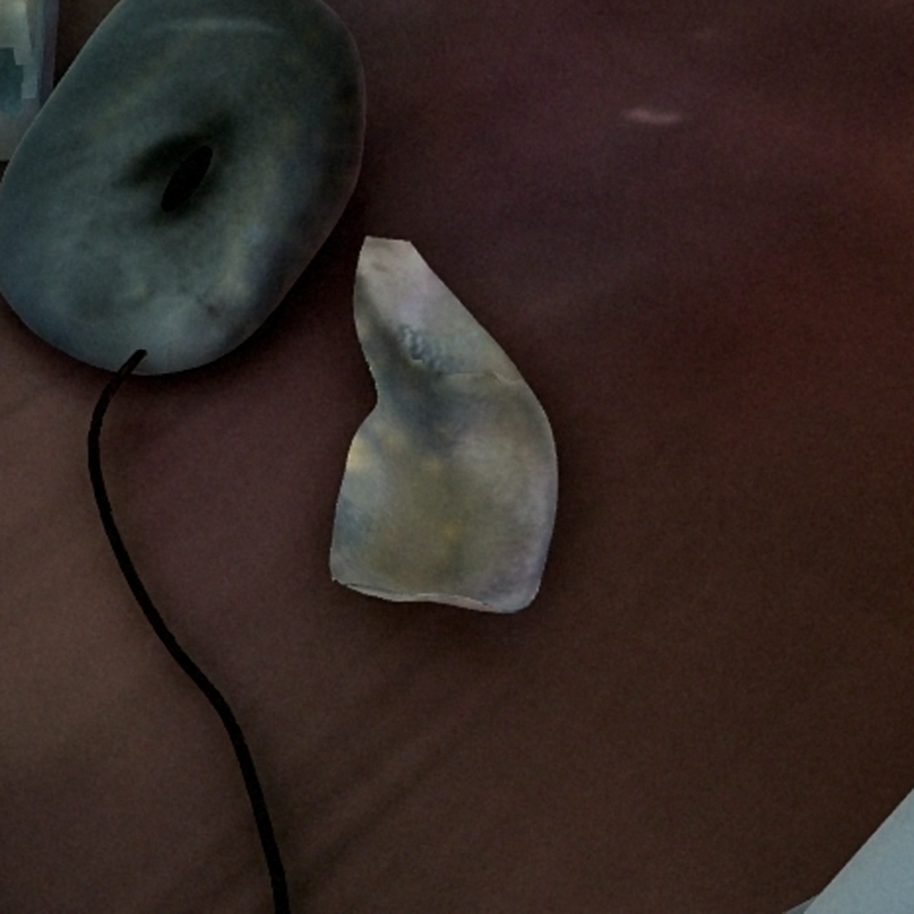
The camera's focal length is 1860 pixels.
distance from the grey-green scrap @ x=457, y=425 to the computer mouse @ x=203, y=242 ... 5.5 cm.
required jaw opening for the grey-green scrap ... 3.3 cm.
